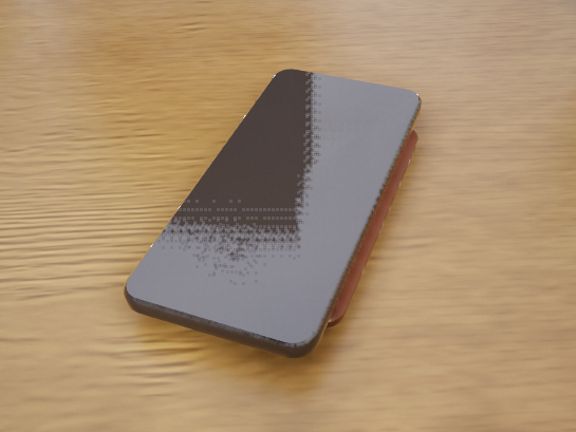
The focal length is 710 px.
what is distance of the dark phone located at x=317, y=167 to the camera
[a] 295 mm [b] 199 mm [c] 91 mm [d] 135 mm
[a] 295 mm
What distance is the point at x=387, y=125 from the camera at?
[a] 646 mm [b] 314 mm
[b] 314 mm
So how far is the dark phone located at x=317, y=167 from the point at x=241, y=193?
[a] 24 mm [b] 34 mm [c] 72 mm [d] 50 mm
[b] 34 mm
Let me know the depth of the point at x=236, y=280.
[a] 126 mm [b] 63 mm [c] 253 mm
[c] 253 mm
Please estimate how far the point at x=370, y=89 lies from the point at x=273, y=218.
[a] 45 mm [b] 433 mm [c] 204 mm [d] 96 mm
[d] 96 mm
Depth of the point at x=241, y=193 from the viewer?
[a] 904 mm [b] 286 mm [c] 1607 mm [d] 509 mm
[b] 286 mm
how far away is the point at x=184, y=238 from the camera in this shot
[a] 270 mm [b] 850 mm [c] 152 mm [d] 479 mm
[a] 270 mm
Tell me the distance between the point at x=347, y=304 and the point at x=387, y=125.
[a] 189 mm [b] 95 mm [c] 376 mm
[b] 95 mm
